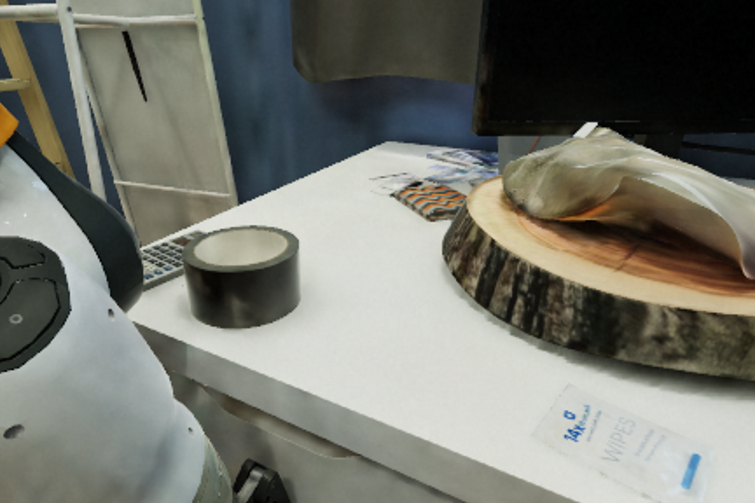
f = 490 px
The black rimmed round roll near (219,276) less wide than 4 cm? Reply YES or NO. NO
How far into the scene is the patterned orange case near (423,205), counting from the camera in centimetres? Approx. 62.5 cm
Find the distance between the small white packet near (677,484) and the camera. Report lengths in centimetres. Approx. 25.1 cm
